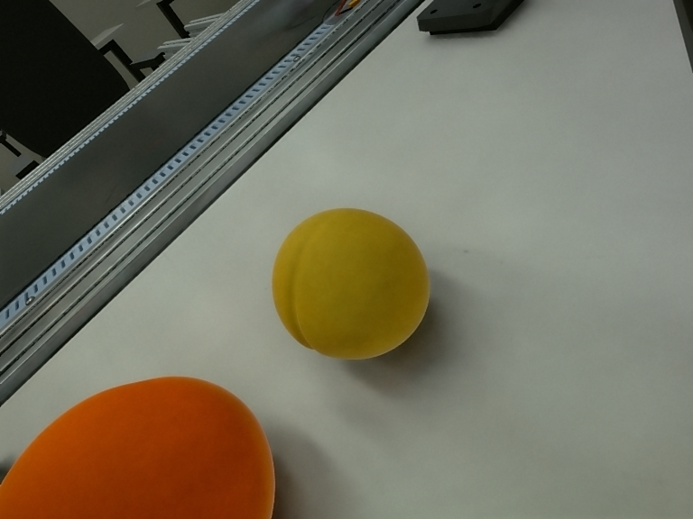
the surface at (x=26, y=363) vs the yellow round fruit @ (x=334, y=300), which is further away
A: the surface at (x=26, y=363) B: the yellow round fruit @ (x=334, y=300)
A
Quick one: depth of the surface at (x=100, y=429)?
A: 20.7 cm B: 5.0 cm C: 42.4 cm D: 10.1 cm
D
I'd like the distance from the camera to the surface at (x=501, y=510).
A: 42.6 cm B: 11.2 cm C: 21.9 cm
B
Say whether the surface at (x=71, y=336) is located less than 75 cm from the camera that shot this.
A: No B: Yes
B
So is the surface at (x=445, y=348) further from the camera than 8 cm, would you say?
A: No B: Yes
B
